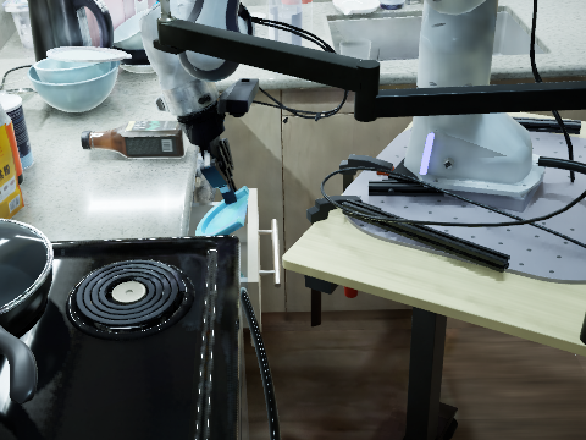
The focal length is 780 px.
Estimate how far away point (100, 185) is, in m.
1.53
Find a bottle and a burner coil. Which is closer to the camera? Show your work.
Bottle: pixel (133, 146), depth ≈ 158.9 cm
Burner coil: pixel (133, 303), depth ≈ 110.5 cm
Comparison: 110.5 < 158.9
Closer: burner coil
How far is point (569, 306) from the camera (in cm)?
102.9
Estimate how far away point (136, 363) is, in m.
1.01
